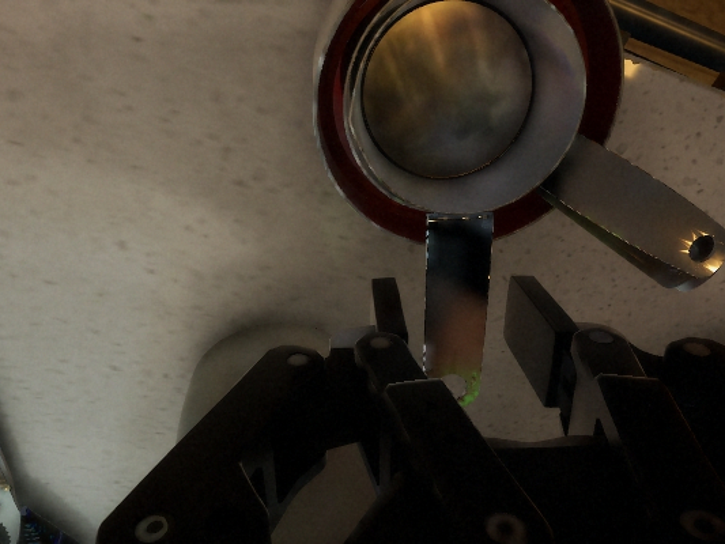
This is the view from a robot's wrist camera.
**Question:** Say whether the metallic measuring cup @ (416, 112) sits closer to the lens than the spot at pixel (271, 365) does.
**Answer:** No

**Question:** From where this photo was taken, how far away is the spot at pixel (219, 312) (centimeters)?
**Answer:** Close to 23.2 cm.

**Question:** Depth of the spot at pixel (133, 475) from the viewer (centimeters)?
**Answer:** I'd estimate 27.9 cm.

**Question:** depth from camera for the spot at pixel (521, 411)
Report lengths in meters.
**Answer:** Approximately 0.303 m.

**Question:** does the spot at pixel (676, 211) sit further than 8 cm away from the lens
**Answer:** Yes

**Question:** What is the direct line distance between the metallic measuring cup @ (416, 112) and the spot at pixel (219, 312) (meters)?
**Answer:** Best guess: 0.119 m.

